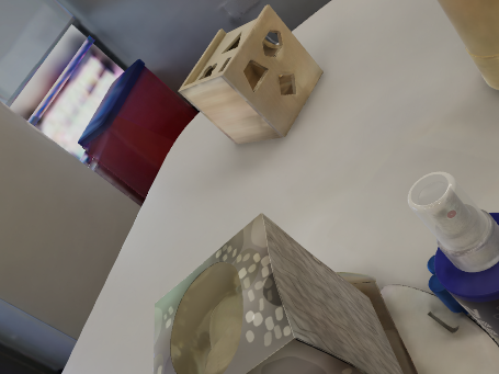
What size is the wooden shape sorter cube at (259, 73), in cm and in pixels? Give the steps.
Physical size ≈ 19.2 cm
Edges: (214, 124), (294, 36)
Size in pixels = √((294 − 214)² + (124 − 36)²) = 119 px
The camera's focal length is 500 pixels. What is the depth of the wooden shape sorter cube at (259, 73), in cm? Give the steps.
Depth = focal length × physical size / size in pixels = 500 × 19.2 / 119 = 80.7 cm
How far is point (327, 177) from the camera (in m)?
0.63
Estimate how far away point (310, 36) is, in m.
0.93
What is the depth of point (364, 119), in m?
0.65
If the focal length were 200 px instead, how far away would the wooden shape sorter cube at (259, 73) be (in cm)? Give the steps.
Depth = focal length × physical size / size in pixels = 200 × 19.2 / 119 = 32.3 cm
